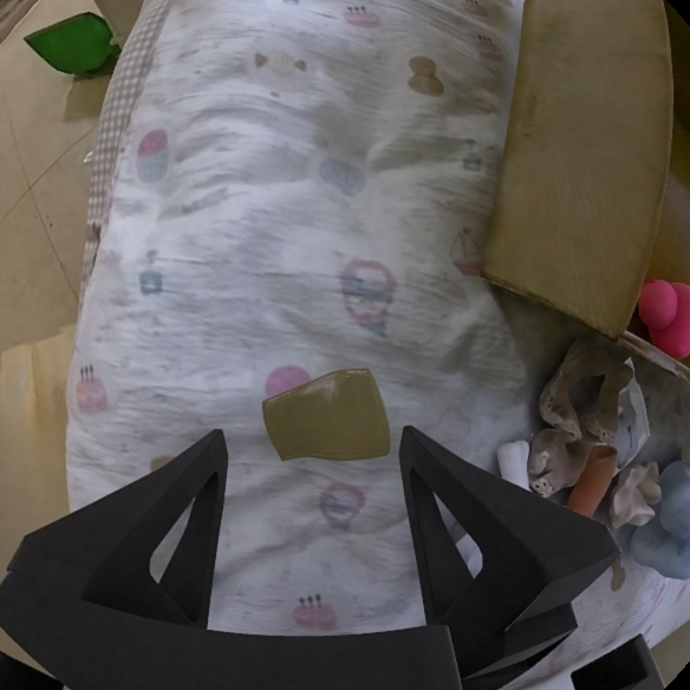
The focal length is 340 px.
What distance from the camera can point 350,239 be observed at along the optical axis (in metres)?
0.135

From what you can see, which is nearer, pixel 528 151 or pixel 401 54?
pixel 528 151

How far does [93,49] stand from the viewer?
0.471 meters

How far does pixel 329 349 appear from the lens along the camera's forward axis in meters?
0.139

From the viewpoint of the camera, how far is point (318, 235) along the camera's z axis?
5.15 inches

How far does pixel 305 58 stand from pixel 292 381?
160 mm

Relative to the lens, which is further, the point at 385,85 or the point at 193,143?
the point at 385,85

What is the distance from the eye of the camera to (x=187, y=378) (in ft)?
0.403

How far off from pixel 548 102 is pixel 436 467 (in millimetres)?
146

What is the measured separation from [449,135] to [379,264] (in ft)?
0.282

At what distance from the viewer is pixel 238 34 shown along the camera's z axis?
4.43 inches

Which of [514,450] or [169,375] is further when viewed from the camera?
[514,450]

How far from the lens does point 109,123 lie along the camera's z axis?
0.152m

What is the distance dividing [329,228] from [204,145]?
70mm

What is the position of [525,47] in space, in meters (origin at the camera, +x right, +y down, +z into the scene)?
(0.101, -0.155, 0.115)

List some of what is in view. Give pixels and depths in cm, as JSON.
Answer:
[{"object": "translucent olive flat sheet", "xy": [332, 430], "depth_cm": 13.1}, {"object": "orange hollow cylinder", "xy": [600, 476], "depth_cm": 13.9}, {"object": "pink rubber duck", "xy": [681, 333], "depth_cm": 13.4}]

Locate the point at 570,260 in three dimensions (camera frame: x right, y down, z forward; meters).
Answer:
(0.072, -0.026, 0.090)

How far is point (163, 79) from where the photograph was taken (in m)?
0.120
